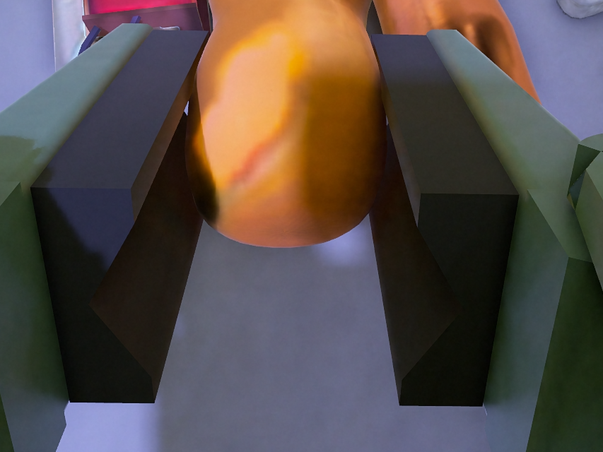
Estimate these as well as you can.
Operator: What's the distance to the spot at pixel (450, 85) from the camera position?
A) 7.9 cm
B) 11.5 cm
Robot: A) 7.9 cm
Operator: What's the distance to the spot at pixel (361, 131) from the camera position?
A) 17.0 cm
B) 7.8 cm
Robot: B) 7.8 cm
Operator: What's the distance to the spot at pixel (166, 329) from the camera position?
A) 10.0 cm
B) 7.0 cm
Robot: B) 7.0 cm
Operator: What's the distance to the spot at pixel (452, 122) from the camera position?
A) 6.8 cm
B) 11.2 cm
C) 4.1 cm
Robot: A) 6.8 cm
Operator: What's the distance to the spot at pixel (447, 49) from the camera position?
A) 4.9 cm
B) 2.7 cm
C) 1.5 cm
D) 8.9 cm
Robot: D) 8.9 cm
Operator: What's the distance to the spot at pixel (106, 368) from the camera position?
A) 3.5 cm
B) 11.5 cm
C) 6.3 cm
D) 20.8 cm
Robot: C) 6.3 cm
